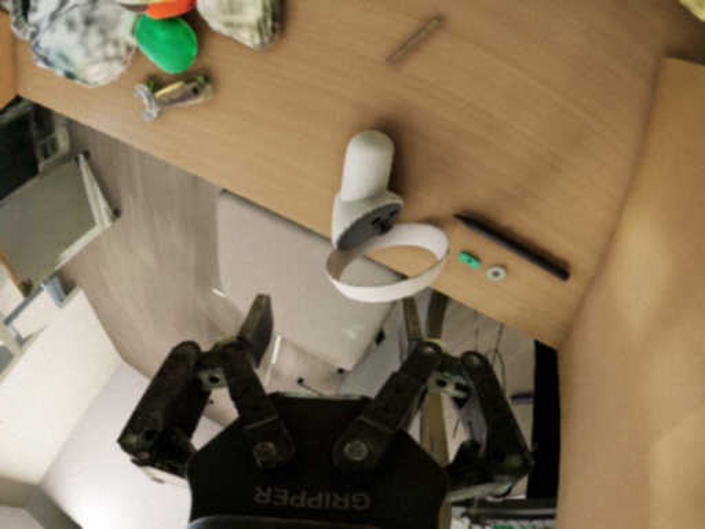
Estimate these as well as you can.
In this picture, how far from the camera is the controller at pixel (361, 192)?
Options: 12.5 centimetres | 25.9 centimetres
=> 25.9 centimetres
How far back from the lens is the pen at pixel (528, 254)?
Options: 17.2 centimetres | 6.7 centimetres | 10.7 centimetres | 27.5 centimetres
=> 27.5 centimetres
Find the depth of the point at (460, 229).
Options: 45.2 centimetres | 19.4 centimetres | 29.6 centimetres
=> 29.6 centimetres
in the picture how much farther away the point at (138, 94) is than the thin brown stick at pixel (433, 21)
Options: 16.3 centimetres | 4.6 centimetres | 7.0 centimetres | 10.7 centimetres
=> 10.7 centimetres
